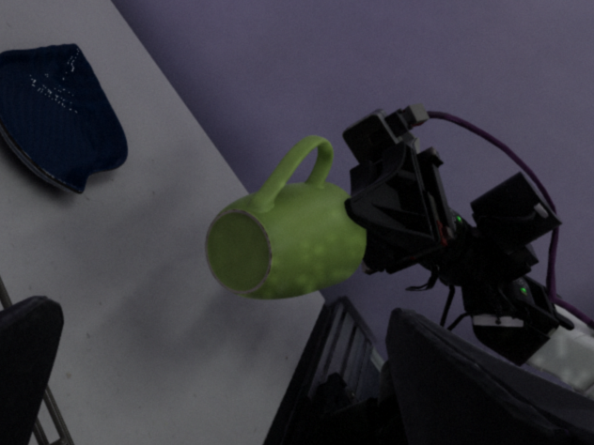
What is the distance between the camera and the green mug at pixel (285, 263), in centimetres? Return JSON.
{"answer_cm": 36}
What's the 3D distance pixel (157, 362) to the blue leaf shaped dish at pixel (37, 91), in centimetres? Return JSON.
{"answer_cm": 31}
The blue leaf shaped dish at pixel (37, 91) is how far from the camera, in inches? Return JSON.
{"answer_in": 23}
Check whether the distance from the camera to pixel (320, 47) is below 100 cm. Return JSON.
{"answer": true}
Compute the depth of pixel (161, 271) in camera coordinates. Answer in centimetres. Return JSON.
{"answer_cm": 61}
